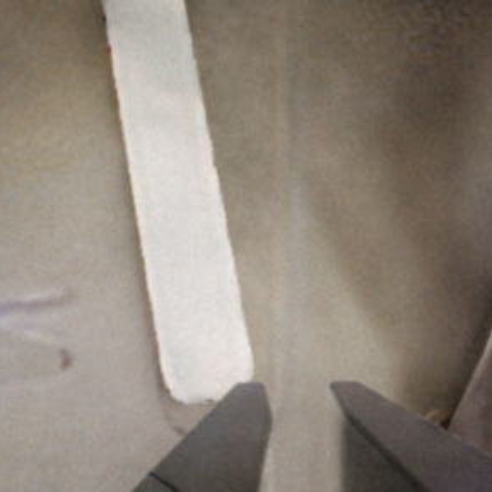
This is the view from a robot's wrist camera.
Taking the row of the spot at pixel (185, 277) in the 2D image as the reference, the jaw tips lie below it.
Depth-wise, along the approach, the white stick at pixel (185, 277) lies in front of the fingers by 5 centimeters.
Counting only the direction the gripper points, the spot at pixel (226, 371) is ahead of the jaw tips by 4 centimeters.
